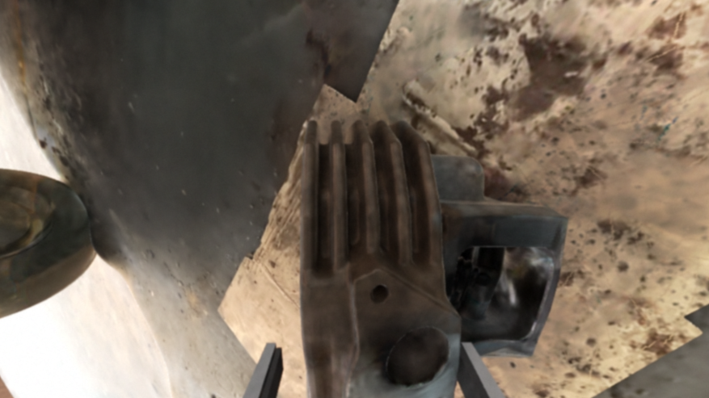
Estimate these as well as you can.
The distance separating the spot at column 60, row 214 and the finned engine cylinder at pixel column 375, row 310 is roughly 1.006 meters.
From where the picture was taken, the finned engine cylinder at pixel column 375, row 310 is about 0.091 meters away.
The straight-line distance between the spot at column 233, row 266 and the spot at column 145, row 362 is 0.906 meters.
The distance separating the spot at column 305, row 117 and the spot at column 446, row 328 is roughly 0.256 meters.
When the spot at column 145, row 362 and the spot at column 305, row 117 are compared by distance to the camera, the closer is the spot at column 305, row 117.
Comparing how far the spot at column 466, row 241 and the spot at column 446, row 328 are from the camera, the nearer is the spot at column 446, row 328.
